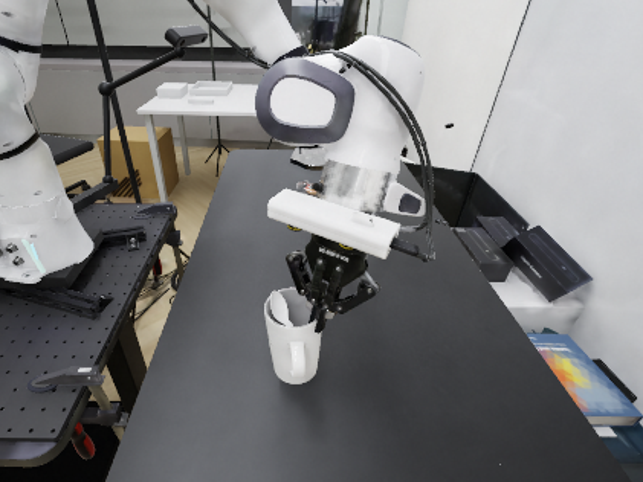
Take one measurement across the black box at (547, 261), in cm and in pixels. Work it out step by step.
Physical size: about 12.6 cm
Endpoints: (530, 280), (561, 248)
Size in the image = sqrt((561 - 530)^2 + (280 - 248)^2) = 45 px
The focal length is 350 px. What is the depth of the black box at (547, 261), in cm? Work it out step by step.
Depth = focal length * physical size / size in the image = 350 * 12.6 / 45 = 98.0 cm
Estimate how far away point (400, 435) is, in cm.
51.1
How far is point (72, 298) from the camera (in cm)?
66.1
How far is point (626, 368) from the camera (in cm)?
88.2
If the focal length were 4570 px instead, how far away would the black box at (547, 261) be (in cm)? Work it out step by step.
Depth = focal length * physical size / size in the image = 4570 * 12.6 / 45 = 1279.6 cm
